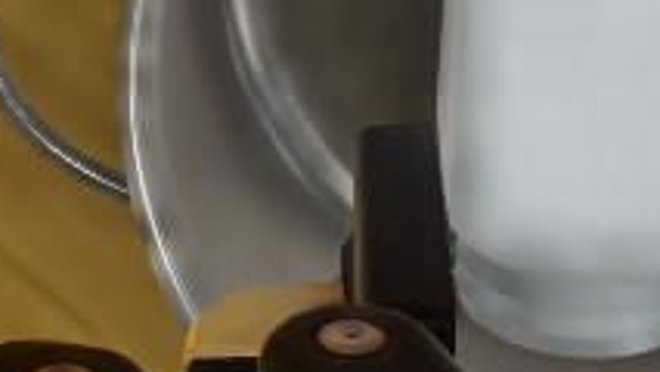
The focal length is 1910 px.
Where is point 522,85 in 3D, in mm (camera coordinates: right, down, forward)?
(21, -11, 209)

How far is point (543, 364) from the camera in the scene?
259 millimetres

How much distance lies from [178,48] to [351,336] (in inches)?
4.25

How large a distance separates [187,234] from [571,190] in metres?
0.043

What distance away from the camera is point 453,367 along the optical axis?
0.396 ft

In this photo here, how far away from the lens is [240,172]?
9.65 inches

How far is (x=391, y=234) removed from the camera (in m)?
0.144

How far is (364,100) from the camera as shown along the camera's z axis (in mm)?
253

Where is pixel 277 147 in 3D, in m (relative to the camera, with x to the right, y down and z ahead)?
(-0.007, -0.005, 0.253)

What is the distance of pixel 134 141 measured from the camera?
7.69 inches

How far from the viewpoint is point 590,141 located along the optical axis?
212 millimetres

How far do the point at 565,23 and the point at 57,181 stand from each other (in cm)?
8.4

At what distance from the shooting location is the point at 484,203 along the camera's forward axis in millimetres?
215
